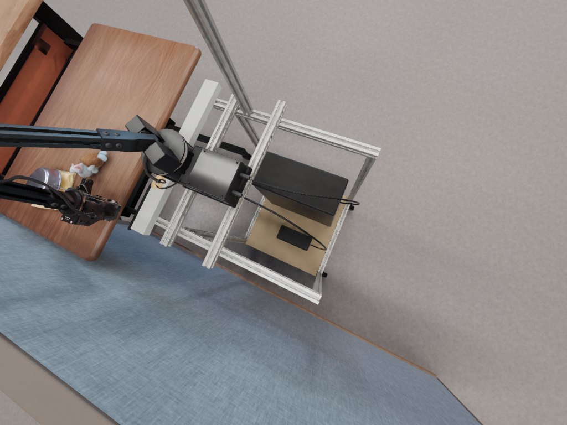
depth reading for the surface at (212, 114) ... 131.2cm
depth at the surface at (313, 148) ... 117.8cm
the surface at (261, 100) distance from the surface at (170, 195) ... 74.9cm
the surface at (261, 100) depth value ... 127.9cm
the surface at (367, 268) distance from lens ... 103.1cm
